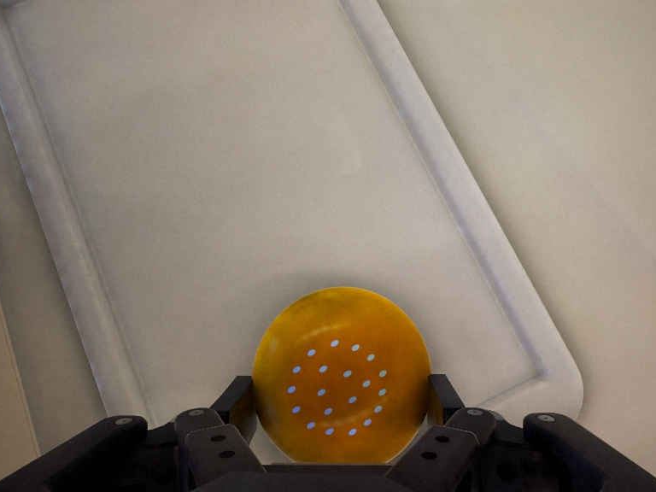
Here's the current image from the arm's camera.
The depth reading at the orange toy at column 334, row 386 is sixteen centimetres.
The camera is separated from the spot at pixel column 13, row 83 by twenty-three centimetres.
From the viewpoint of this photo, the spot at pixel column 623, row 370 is nineteen centimetres away.
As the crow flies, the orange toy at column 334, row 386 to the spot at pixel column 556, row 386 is ten centimetres.
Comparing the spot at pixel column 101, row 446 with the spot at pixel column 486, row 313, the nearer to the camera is the spot at pixel column 101, row 446.
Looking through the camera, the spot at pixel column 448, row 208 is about twenty centimetres away.
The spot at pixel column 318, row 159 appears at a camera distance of twenty-one centimetres.
